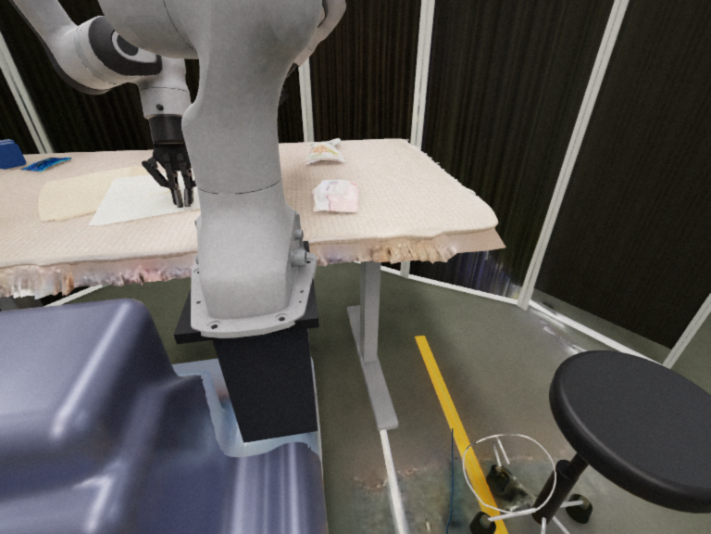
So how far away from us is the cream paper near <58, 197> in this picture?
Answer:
0.807 m
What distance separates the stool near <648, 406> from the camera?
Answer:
0.553 m
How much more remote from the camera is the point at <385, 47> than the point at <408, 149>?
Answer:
0.208 m
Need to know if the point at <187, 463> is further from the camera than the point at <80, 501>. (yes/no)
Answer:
Yes
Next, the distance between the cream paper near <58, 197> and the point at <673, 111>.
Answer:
1.629 m
